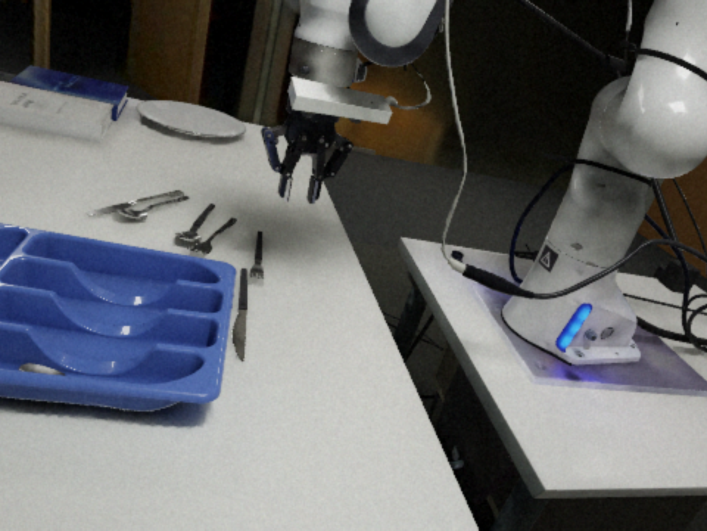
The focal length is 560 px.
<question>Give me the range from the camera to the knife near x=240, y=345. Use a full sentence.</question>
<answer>Seen from the camera, the knife near x=240, y=345 lies at a depth of 27.4 in.</answer>
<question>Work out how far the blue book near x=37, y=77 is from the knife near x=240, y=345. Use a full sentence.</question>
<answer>The vector from the blue book near x=37, y=77 to the knife near x=240, y=345 has a length of 41.9 in.</answer>
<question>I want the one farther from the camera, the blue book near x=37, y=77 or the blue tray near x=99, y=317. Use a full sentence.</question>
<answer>In terms of distance to the camera, between the blue book near x=37, y=77 and the blue tray near x=99, y=317 the larger belongs to the blue book.</answer>
